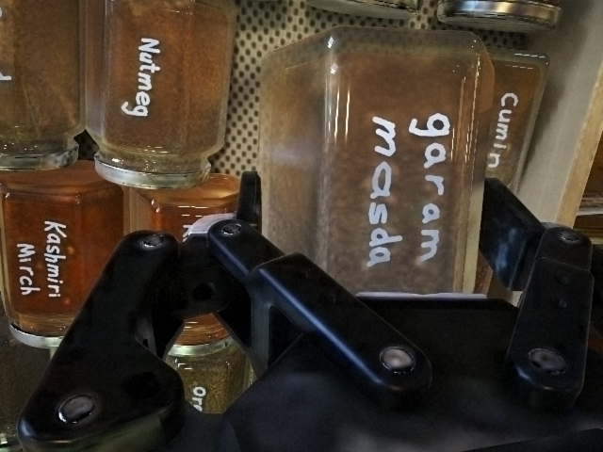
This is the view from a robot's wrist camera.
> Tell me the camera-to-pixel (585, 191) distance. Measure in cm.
83.5 centimeters
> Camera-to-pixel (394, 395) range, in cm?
7.3 centimeters
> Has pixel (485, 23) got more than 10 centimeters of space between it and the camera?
yes
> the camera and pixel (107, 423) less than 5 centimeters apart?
no
